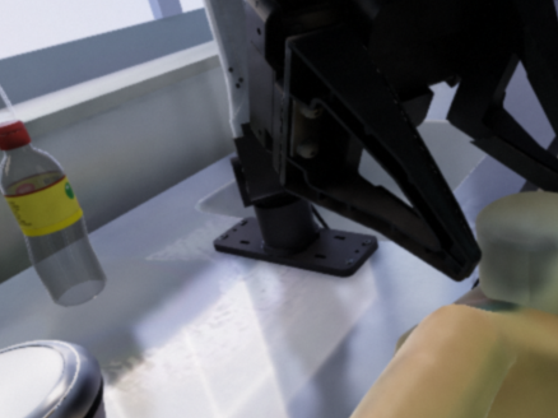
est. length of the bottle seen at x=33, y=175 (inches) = 8
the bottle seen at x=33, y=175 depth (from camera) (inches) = 21
